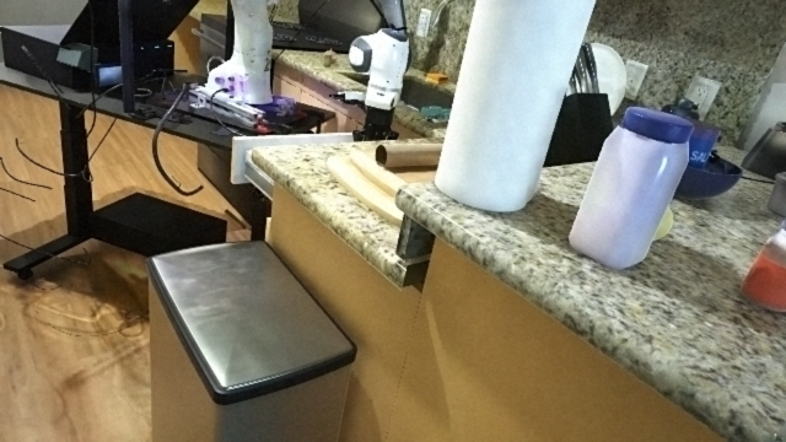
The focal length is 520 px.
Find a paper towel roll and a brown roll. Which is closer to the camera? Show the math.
Paper towel roll: at (506, 77), depth ~ 63.0 cm
Brown roll: at (403, 156), depth ~ 102.4 cm
Depths: 63.0 < 102.4
Closer to the camera: paper towel roll
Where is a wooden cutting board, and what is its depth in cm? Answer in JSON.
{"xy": [382, 206], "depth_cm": 90.1}
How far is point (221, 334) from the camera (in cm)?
86.4
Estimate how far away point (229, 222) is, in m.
2.546
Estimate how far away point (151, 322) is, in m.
1.068
